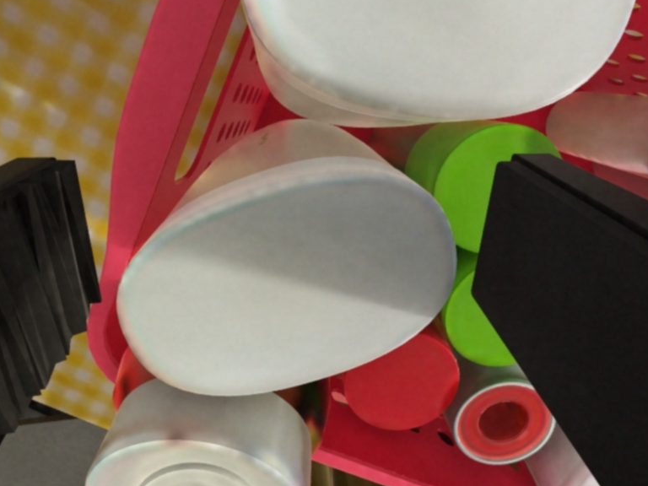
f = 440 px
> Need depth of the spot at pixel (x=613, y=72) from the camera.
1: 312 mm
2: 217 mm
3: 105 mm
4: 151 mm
2
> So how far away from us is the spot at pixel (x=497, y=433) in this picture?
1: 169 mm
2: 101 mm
1
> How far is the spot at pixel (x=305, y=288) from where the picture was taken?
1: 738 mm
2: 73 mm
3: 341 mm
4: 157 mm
2
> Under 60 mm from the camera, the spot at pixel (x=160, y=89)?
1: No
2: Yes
1
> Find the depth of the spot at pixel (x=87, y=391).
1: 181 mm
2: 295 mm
2
